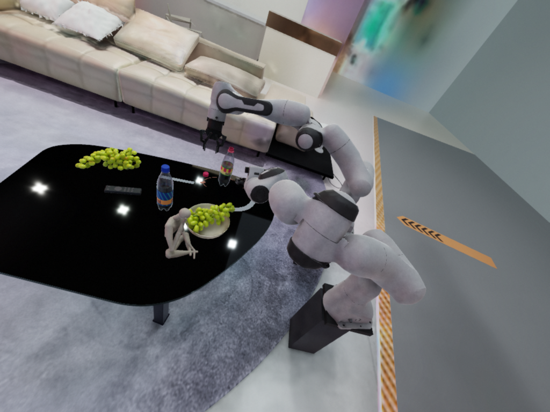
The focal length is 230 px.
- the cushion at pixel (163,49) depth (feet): 7.1
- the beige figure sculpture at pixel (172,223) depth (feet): 2.6
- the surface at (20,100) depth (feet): 5.9
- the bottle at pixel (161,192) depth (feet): 3.1
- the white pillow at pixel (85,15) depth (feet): 6.5
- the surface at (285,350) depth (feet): 3.8
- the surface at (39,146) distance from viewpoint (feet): 5.0
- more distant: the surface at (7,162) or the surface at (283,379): surface at (7,162)
